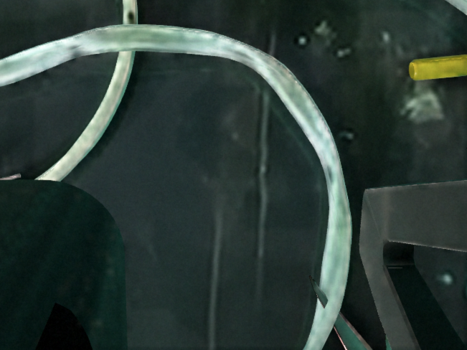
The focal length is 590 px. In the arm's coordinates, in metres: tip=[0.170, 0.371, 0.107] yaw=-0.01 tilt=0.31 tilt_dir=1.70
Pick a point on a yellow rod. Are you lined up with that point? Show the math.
Yellow rod: at (419, 68)
Going straight down, the gripper lands at: (173, 201)
Offset right in the picture ≈ 0.078 m
Offset up in the picture ≈ 0.043 m
Picture right, in the arm's axes = (cos(yaw), sin(yaw)) = (cos(-0.01), sin(-0.01)) = (1.000, -0.010)
Picture up, in the arm's axes = (-sin(yaw), cos(yaw)) = (0.010, 1.000)
Move = offset right · picture right + offset up · picture up = 0.078 · (1.000, -0.010) + 0.043 · (0.010, 1.000) = (0.078, 0.042) m
New position = tip + move = (0.170, 0.371) + (0.078, 0.042) = (0.248, 0.413) m
Length of the move = √(0.078² + 0.042²) = 0.089 m
Lined up (within 0.02 m)? 0.089 ≥ 0.02, so no
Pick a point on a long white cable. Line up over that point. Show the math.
Long white cable: at (284, 79)
Going straight down, the gripper lands at: (173, 201)
Offset right in the picture ≈ 0.036 m
Offset up in the picture ≈ 0.039 m
Picture right, in the arm's axes = (cos(yaw), sin(yaw)) = (cos(-0.01), sin(-0.01)) = (1.000, -0.010)
Picture up, in the arm's axes = (-sin(yaw), cos(yaw)) = (0.010, 1.000)
Move = offset right · picture right + offset up · picture up = 0.036 · (1.000, -0.010) + 0.039 · (0.010, 1.000) = (0.036, 0.039) m
New position = tip + move = (0.170, 0.371) + (0.036, 0.039) = (0.206, 0.410) m
Length of the move = √(0.036² + 0.039²) = 0.053 m
Lined up before moving (within 0.02 m)? 0.053 ≥ 0.02, so no
